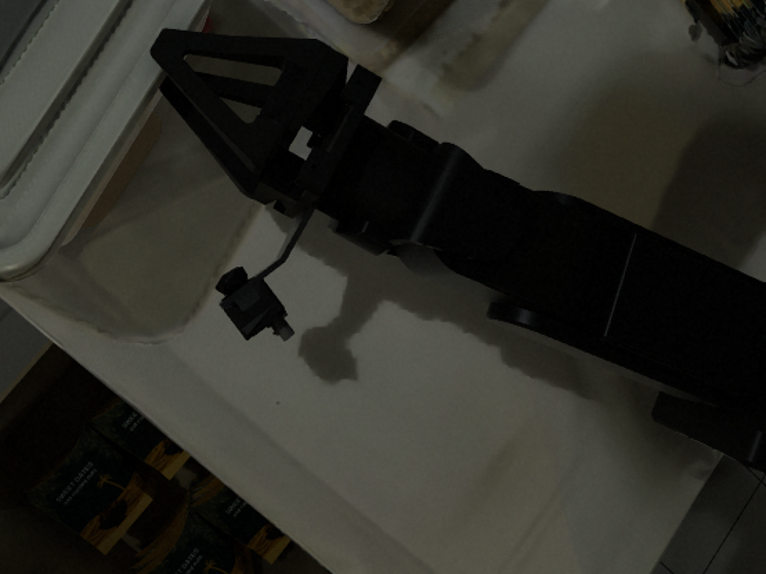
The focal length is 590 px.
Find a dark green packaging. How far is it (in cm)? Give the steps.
Pixel: (101, 488)
Endpoints: (59, 465), (129, 528)
Size in pixels = √((129 − 59)² + (528 − 465)²) = 94 px
True size ≈ 14.8 cm
Depth = focal length × true size ÷ size in pixels = 590 × 14.8 ÷ 94 = 92.9 cm
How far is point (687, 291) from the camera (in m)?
0.325
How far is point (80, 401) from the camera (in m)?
1.090
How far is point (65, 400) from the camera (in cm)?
108.4
